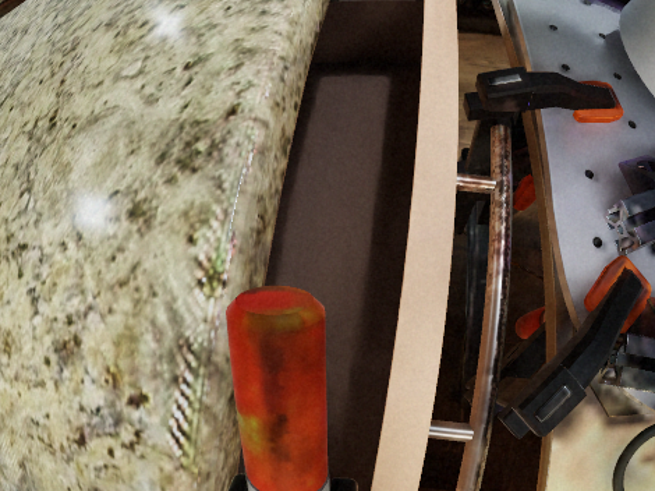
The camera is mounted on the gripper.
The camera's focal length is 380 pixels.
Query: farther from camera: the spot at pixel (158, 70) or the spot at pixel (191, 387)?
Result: the spot at pixel (158, 70)
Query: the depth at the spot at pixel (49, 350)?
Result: 128 millimeters
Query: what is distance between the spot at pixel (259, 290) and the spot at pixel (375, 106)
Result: 236 millimeters
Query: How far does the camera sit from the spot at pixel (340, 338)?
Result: 233 millimeters
